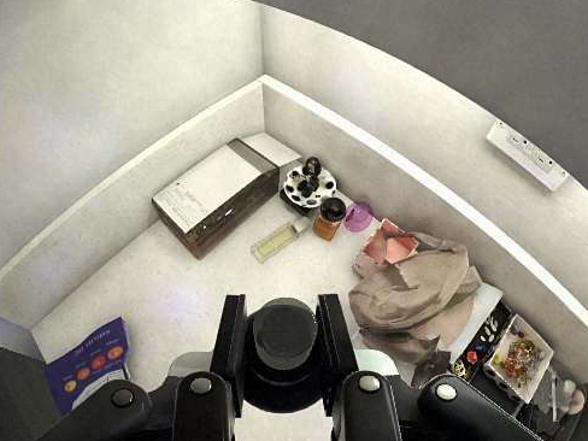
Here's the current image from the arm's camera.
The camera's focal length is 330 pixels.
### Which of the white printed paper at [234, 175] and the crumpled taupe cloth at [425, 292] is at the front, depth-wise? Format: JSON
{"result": "crumpled taupe cloth"}

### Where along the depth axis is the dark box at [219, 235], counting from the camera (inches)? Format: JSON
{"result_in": 21.6}

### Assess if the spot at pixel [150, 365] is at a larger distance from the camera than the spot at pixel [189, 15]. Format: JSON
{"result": true}

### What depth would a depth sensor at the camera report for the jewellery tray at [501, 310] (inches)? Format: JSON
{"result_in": 18.7}

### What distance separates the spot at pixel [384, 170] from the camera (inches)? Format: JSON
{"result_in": 20.0}

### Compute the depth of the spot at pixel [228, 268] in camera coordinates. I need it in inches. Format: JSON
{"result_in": 21.7}

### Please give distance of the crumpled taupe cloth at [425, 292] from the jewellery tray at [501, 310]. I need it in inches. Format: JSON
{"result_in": 9.0}

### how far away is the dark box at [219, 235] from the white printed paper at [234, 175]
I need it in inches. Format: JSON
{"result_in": 4.2}

